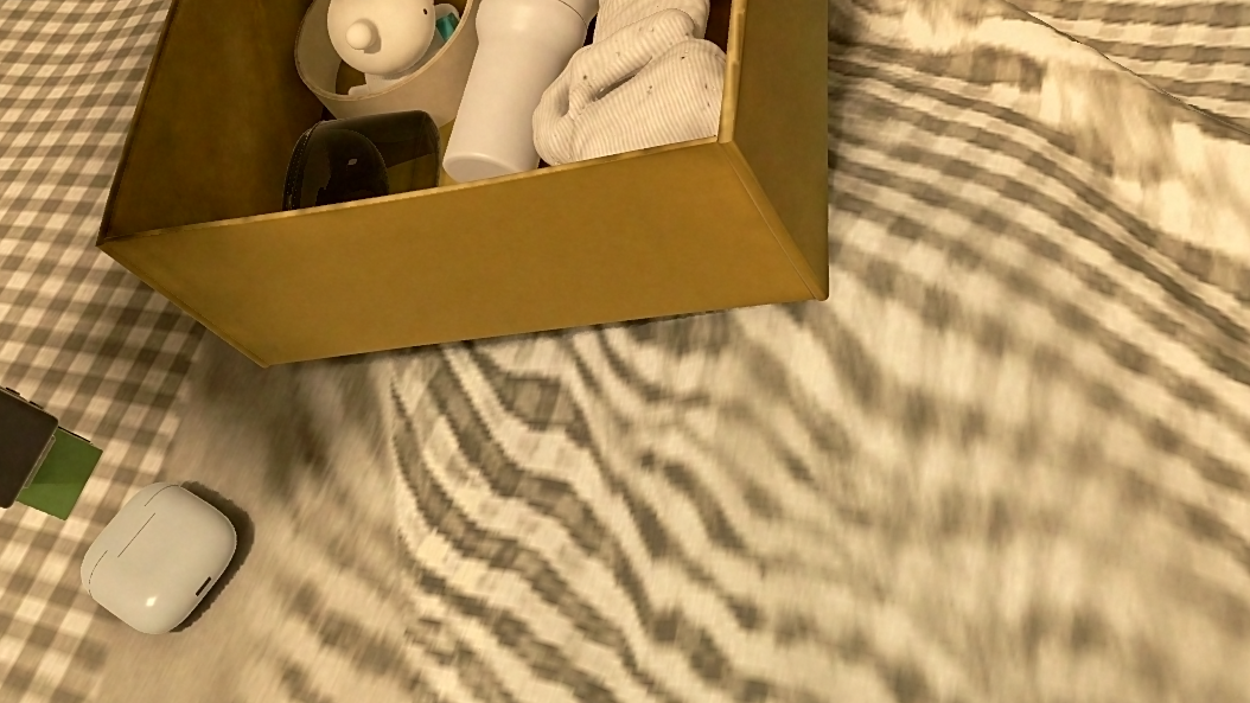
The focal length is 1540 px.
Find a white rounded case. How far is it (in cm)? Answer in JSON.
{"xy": [154, 581], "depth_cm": 54.6}
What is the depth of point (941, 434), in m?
0.472
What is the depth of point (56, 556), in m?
0.596
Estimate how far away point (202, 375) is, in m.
0.632
